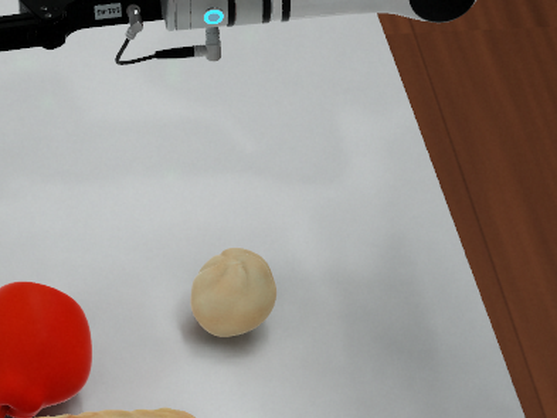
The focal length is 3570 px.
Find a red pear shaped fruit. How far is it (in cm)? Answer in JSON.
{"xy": [17, 352], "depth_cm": 238.3}
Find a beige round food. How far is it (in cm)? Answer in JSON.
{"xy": [250, 292], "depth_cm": 245.0}
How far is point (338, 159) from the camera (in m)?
2.628
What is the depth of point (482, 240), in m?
3.704
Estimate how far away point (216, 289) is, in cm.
244.9
